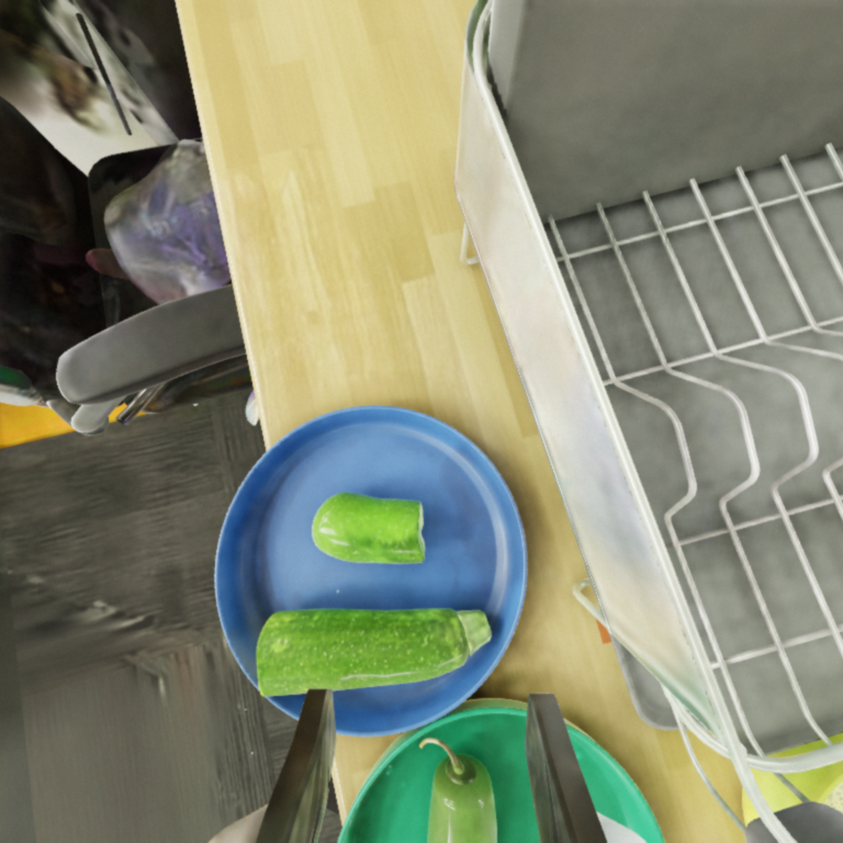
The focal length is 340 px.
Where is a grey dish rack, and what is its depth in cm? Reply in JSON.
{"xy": [626, 542], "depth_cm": 12.4}
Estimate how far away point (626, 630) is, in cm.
14.7
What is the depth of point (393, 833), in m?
0.200
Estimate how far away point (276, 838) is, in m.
0.065
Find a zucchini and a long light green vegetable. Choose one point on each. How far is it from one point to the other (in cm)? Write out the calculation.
Zucchini: pixel (388, 659), depth: about 18.0 cm
Long light green vegetable: pixel (452, 819), depth: about 17.1 cm
Gap across the image: about 8.2 cm
Depth gap = 18.0 - 17.1 = 0.9 cm
Distance = sqrt(gap across the image^2 + depth gap^2) = sqrt(8.2^2 + 0.9^2) = 8.2 cm
